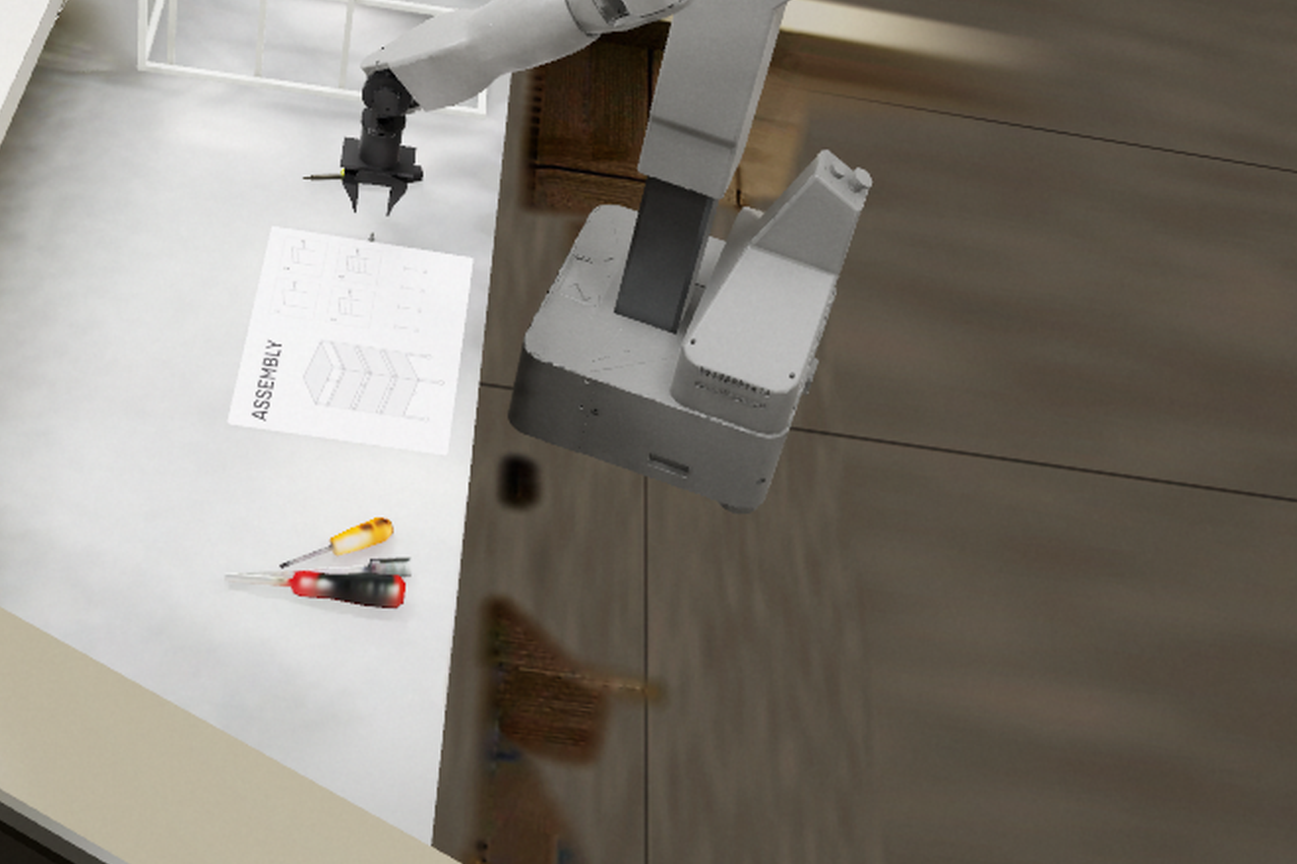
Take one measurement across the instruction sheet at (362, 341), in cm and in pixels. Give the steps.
True size ≈ 28.6 cm
Opposite edges: (250, 325), (460, 355)
Apparent size = √((460 − 250)² + (355 − 325)²) = 212 px
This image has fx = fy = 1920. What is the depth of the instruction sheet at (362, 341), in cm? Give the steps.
Depth = focal length × true size ÷ apparent size = 1920 × 28.6 ÷ 212 = 259.0 cm
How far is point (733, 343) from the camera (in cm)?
332.2
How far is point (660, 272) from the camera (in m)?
3.441
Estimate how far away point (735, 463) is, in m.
3.417
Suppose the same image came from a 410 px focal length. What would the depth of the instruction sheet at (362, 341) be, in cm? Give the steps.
Depth = focal length × true size ÷ apparent size = 410 × 28.6 ÷ 212 = 55.3 cm
